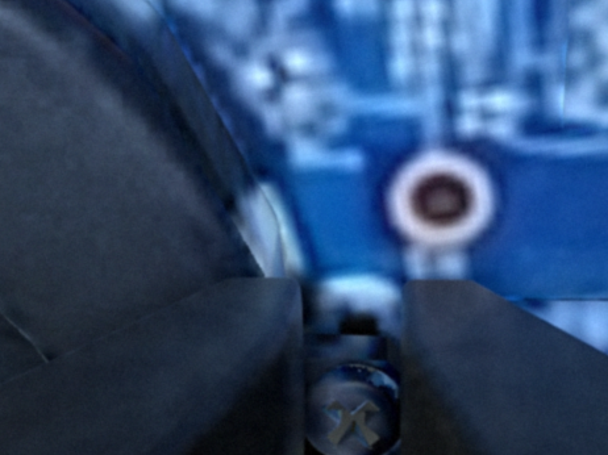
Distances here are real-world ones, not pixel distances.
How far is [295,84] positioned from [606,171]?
20mm

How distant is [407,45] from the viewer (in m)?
0.08

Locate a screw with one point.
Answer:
(363, 401)

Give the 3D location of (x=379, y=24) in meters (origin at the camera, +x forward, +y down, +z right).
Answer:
(0.078, -0.012, 0.004)

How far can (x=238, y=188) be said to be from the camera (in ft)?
0.26

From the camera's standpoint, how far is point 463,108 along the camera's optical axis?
0.08m

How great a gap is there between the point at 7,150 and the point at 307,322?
0.02 meters

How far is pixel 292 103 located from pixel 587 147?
0.059 ft

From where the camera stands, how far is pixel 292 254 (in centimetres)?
8.6

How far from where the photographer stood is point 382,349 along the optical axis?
0.268 feet

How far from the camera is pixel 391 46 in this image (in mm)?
79

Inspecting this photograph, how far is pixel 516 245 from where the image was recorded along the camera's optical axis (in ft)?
0.28

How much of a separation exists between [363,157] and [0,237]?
0.02 meters

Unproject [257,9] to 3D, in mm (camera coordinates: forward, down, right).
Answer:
(78, -13, -3)

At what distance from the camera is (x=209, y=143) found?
0.254 feet
